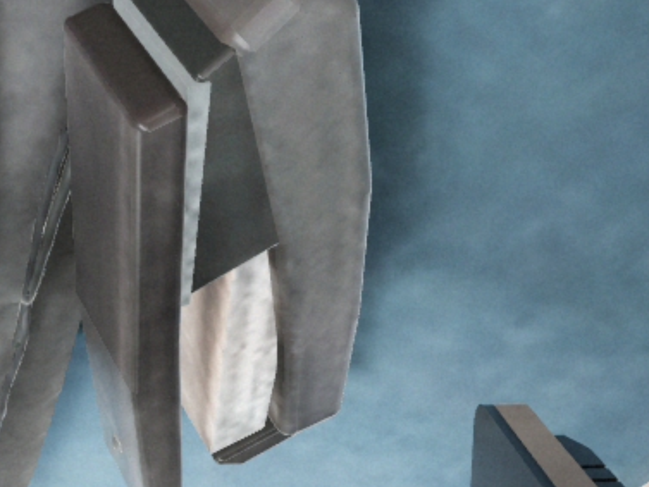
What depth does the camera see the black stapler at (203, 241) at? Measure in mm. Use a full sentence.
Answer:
The black stapler at (203, 241) sits 156mm from the camera.
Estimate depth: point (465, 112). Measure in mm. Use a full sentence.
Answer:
Seen from the camera, point (465, 112) lies at a depth of 203mm.
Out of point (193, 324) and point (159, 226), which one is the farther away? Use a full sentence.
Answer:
Of point (193, 324) and point (159, 226), the more distant from the viewpoint is point (193, 324).
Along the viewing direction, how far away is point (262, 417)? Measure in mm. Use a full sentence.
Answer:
Point (262, 417) sits 214mm from the camera.
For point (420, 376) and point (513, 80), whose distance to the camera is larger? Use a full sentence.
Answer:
Checking point (420, 376) against point (513, 80), the farther from the camera turns out to be point (420, 376).
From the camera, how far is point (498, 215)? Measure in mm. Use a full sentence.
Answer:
From the lens, point (498, 215) is about 221mm away.
